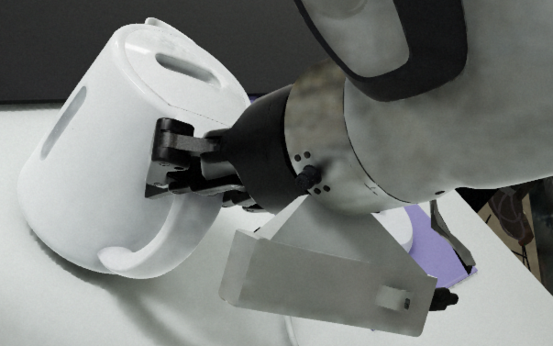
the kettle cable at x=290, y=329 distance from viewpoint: 0.75 m.
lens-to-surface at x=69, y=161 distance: 0.62 m.
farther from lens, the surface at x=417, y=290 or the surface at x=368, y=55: The surface at x=417, y=290.
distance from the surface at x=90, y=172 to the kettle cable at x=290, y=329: 0.24 m.
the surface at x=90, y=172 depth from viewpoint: 0.62 m.
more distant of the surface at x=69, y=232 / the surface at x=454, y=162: The surface at x=69, y=232.
